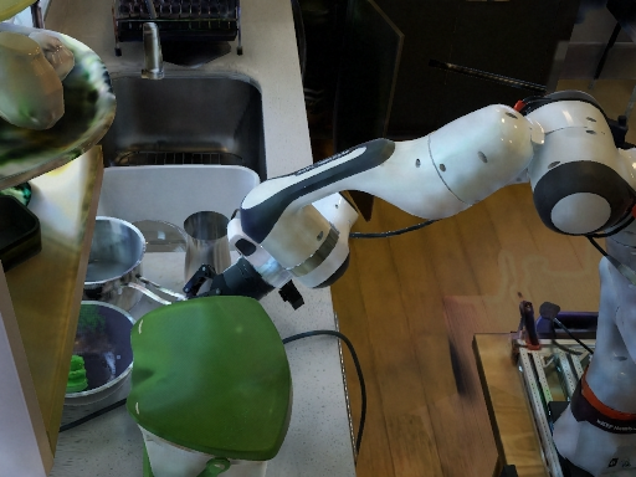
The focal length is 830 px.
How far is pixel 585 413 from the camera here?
4.480 feet

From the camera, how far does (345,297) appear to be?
110.92 inches

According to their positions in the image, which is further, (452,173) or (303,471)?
(303,471)

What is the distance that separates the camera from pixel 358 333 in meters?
2.697

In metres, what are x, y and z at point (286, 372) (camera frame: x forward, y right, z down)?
(1.109, -0.042, 0.178)

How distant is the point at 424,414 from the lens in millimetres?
2468

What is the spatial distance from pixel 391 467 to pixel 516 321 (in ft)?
2.429

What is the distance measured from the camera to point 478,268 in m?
2.964

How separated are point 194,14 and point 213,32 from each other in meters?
0.118

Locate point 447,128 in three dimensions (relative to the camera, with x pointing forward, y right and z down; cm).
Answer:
(106.1, 16.5, -14.0)

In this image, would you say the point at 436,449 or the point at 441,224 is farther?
the point at 441,224

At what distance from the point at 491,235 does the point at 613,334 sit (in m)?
1.827

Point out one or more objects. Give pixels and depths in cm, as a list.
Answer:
- white bin [199, 416]: 103.1 cm

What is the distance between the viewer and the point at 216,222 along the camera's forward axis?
144.4cm

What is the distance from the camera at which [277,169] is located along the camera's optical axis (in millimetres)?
1807

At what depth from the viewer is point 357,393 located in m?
2.513

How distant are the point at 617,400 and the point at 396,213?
6.253 ft

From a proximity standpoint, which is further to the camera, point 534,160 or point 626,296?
point 626,296
